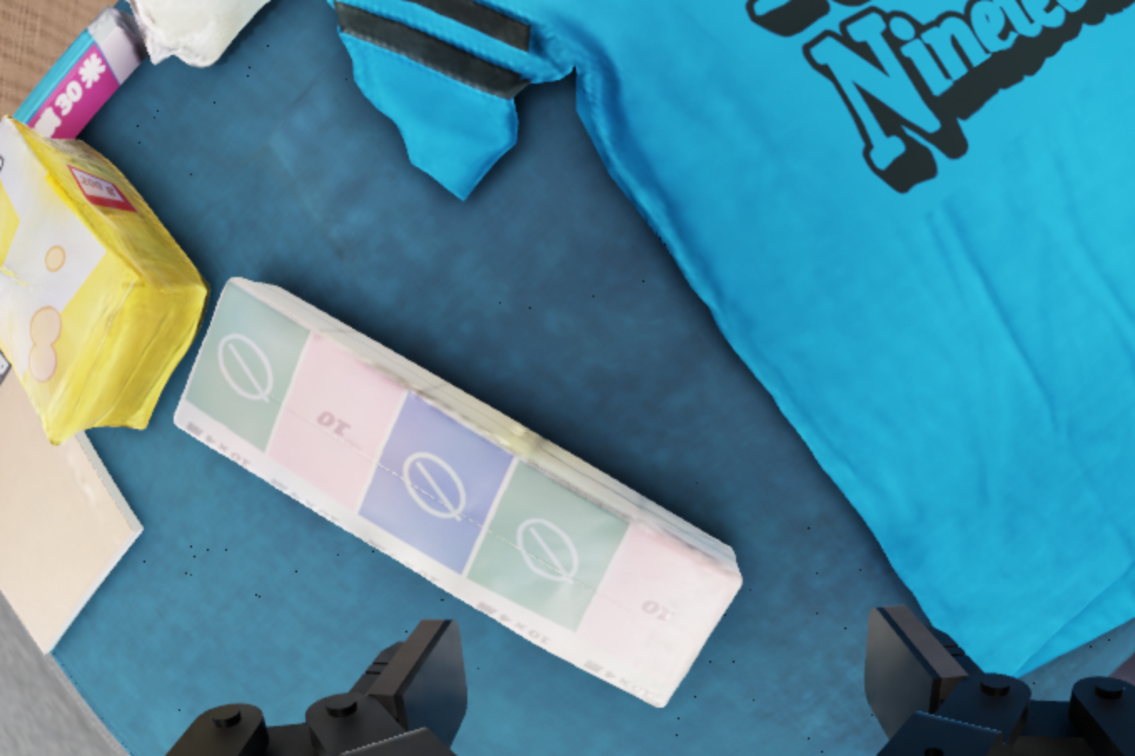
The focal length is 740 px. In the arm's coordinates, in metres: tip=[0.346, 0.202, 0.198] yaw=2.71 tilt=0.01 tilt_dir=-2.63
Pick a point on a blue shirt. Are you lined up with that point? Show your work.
Blue shirt: at (1032, 146)
Going straight down, the gripper lands at: (654, 475)
Gap right in the picture ≈ 0.201 m
Gap up in the picture ≈ 0.170 m
Picture right, in the arm's axes = (cos(yaw), sin(yaw)) = (cos(2.71), sin(2.71)) = (-0.908, 0.418)
Picture up, in the arm's axes = (-sin(yaw), cos(yaw)) = (-0.418, -0.908)
Move = gap right × picture right + gap up × picture up = 0.201 × (-0.908, 0.418) + 0.170 × (-0.418, -0.908) = (-0.254, -0.070) m
Goal = tip + move = (0.346, 0.202) + (-0.254, -0.070) = (0.092, 0.132) m
Length of the move = √((-0.254)² + (-0.070)²) = 0.263 m
Lined up (within 0.02 m)? 0.263 ≥ 0.02, so no
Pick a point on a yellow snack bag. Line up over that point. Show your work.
Yellow snack bag: at (116, 344)
Going straight down, the gripper lands at: (654, 475)
Gap right in the picture ≈ -0.253 m
Gap up in the picture ≈ 0.082 m
Picture right, in the arm's axes = (cos(yaw), sin(yaw)) = (cos(2.71), sin(2.71)) = (-0.908, 0.418)
Picture up, in the arm's axes = (-sin(yaw), cos(yaw)) = (-0.418, -0.908)
Move = gap right × picture right + gap up × picture up = -0.253 × (-0.908, 0.418) + 0.082 × (-0.418, -0.908) = (0.195, -0.180) m
Goal = tip + move = (0.346, 0.202) + (0.195, -0.180) = (0.541, 0.022) m
Length of the move = √(0.195² + (-0.180)²) = 0.265 m
Lined up already (within 0.02 m)? 0.265 ≥ 0.02, so no
